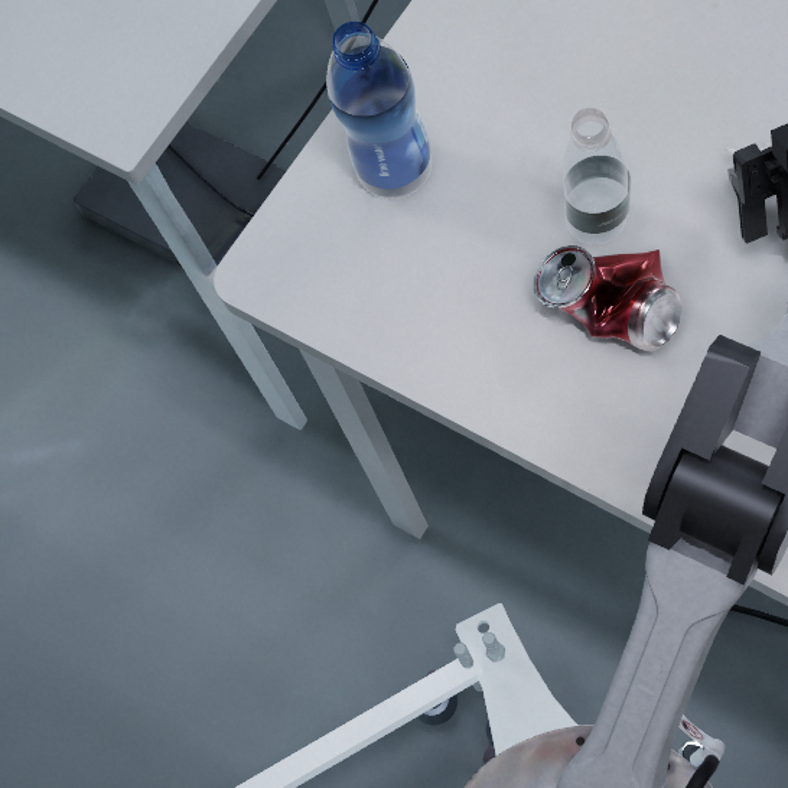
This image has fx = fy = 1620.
* **sensor-to-plastic bottle at (377, 133) distance:** 1.4 m
